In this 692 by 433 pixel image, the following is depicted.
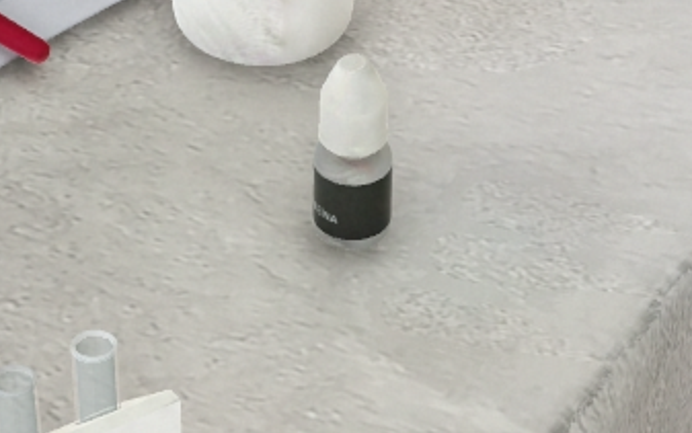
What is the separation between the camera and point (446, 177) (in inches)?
55.62

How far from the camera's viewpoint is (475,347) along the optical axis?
1.359 meters

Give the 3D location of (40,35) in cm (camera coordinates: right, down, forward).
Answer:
(-9.0, -5.3, 145.4)

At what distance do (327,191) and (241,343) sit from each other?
0.050 m

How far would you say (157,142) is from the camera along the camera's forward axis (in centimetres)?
142.3

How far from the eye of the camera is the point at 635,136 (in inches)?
56.19

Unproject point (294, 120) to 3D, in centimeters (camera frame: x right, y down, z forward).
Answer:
(-1.5, -2.8, 143.1)

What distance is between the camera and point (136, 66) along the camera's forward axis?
4.752 feet

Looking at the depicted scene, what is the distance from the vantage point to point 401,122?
143.1cm

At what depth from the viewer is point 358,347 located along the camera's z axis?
135.8cm

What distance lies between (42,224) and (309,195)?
76mm

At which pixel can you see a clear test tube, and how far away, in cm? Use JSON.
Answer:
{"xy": [19, 392], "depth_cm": 124.0}

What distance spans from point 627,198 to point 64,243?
160mm

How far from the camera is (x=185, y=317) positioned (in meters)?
1.367
